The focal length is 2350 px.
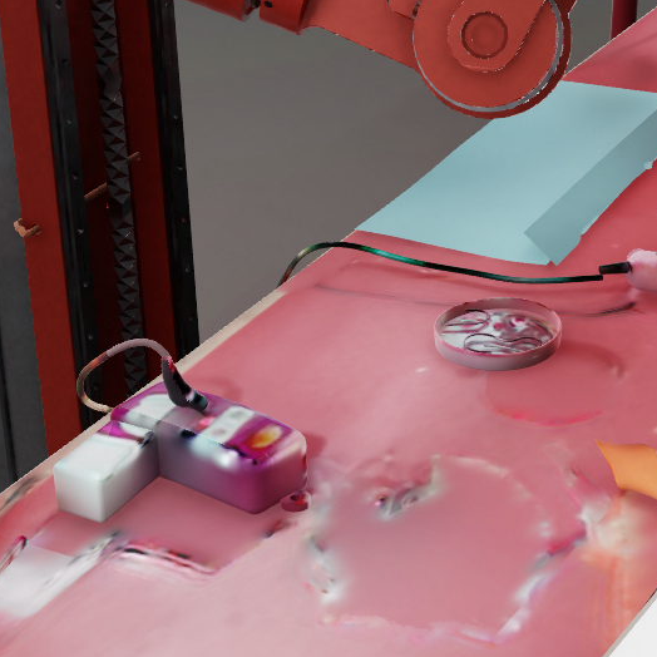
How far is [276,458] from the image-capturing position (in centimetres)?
120.3

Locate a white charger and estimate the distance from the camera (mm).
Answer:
(134, 455), 1213 mm

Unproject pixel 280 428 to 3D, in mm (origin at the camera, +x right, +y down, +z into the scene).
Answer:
(-25, 52, 1221)

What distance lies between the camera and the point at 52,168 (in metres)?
1.57

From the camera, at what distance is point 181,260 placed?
1.71m

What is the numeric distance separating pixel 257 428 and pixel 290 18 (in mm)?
245

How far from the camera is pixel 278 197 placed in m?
3.46

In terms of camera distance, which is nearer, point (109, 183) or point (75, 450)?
point (75, 450)

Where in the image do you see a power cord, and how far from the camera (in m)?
(384, 255), 1.440 m

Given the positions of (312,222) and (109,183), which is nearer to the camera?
(109,183)

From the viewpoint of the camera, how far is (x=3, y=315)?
1691 mm

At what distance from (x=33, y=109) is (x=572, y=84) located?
41.9 cm

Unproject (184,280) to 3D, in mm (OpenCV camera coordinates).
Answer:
(-105, -35, 1715)

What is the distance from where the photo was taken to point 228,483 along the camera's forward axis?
120.6 cm

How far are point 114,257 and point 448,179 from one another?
0.25 metres

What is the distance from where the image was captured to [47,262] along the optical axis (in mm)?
1604

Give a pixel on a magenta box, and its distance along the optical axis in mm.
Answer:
(213, 460), 1207 mm

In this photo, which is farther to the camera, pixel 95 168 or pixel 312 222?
pixel 312 222

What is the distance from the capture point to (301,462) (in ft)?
4.00

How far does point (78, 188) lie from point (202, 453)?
41.1cm

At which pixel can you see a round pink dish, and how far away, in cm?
(522, 329), 137.6 cm
